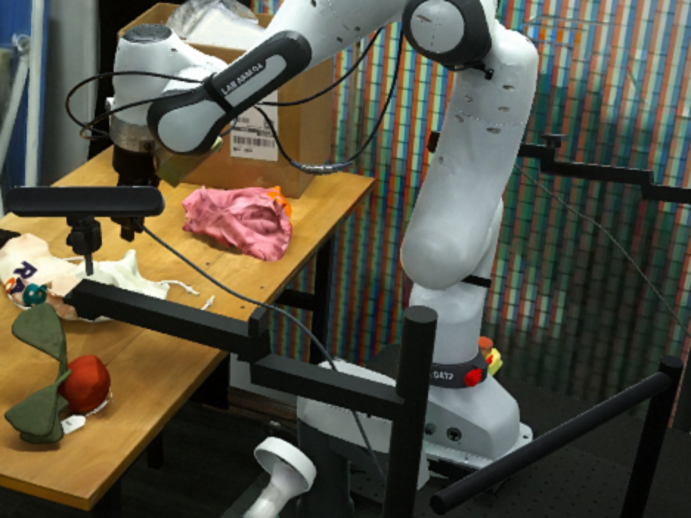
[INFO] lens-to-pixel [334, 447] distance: 1.63 meters
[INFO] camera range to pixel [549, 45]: 2.54 meters
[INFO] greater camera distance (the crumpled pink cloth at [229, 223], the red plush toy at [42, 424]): The crumpled pink cloth
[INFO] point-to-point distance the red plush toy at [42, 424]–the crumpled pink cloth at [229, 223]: 0.66 meters
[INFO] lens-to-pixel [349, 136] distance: 2.81 meters
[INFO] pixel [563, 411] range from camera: 1.98 meters
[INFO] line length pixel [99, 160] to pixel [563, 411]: 1.18 meters
